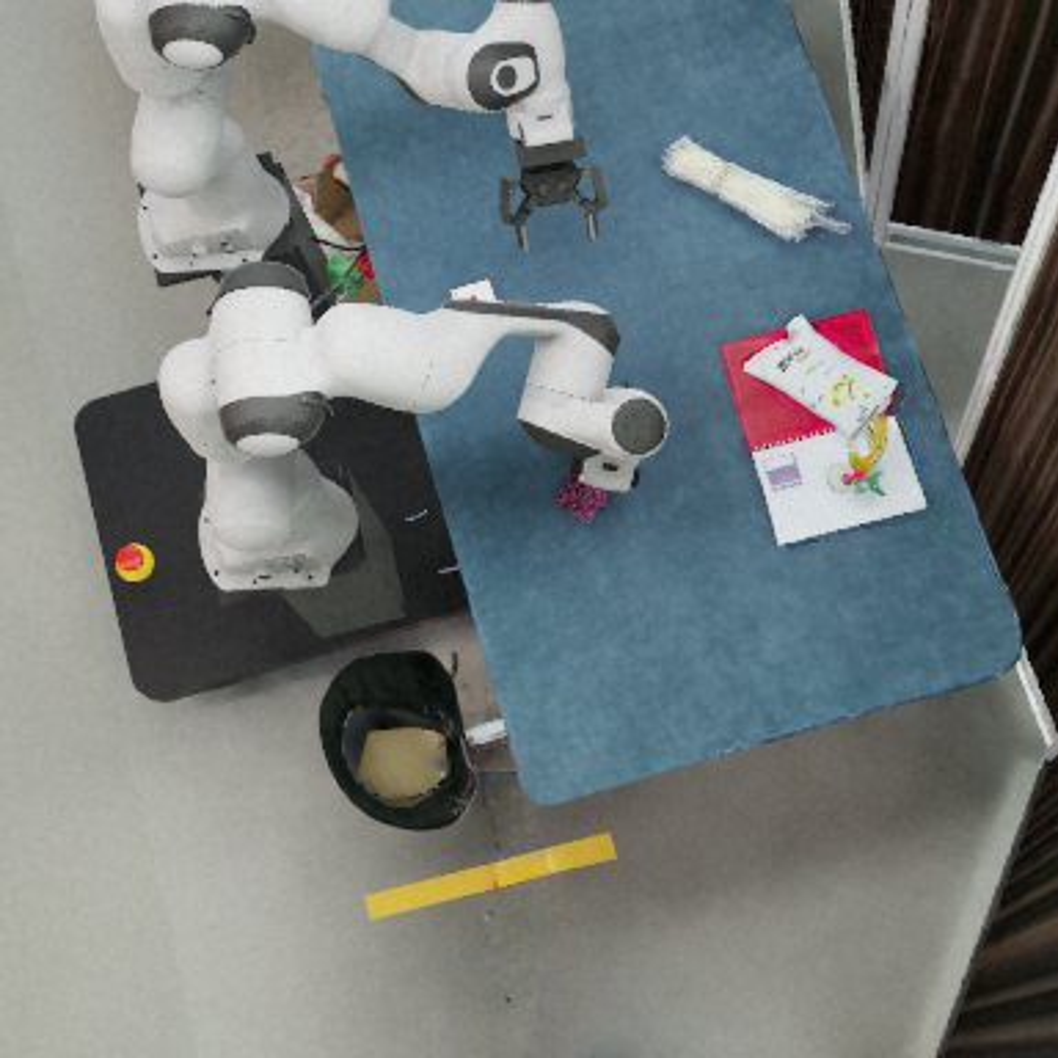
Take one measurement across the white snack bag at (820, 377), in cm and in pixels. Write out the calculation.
Physical span ≈ 9.9 cm
Opposite edges: (803, 404), (840, 349)
Span in pixels = √((840 - 803)² + (404 - 349)²) = 66 px
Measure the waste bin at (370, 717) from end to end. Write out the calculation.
Physical span ≈ 30.1 cm
Opposite edges: (371, 653), (419, 831)
Span in pixels = √((419 - 371)² + (831 - 653)²) = 184 px
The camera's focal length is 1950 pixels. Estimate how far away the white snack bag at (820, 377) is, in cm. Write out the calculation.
Distance = focal length × physical span / span in pixels = 1950 × 9.9 / 66 = 292.5 cm
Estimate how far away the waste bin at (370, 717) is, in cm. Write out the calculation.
Distance = focal length × physical span / span in pixels = 1950 × 30.1 / 184 = 319.0 cm
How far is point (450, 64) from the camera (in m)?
2.505
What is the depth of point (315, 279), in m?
3.037
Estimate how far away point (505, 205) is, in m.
2.653
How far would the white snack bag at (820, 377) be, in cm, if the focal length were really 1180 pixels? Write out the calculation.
Distance = focal length × physical span / span in pixels = 1180 × 9.9 / 66 = 177.0 cm
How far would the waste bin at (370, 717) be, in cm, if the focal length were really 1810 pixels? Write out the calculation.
Distance = focal length × physical span / span in pixels = 1810 × 30.1 / 184 = 296.1 cm
